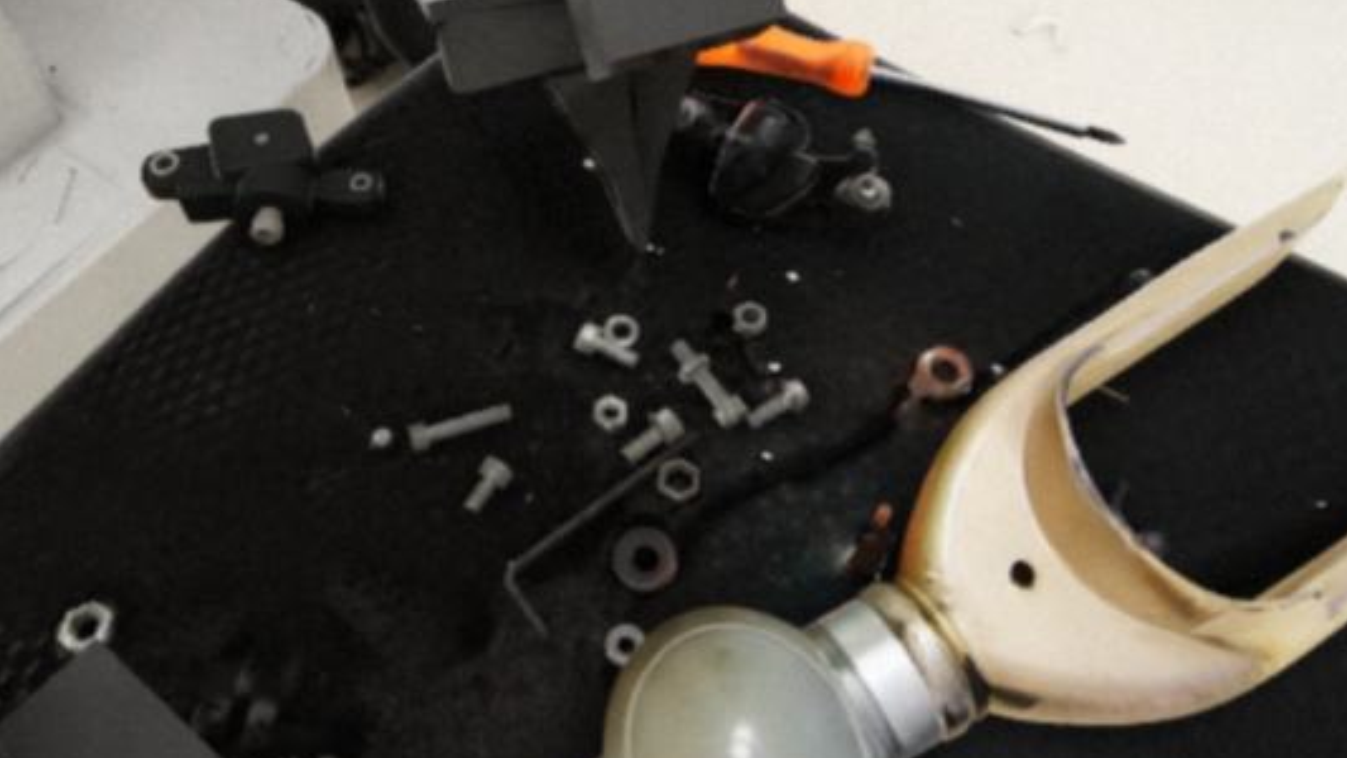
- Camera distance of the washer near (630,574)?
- 330 millimeters
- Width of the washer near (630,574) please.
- 19 millimeters
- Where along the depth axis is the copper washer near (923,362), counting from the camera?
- 370 millimeters
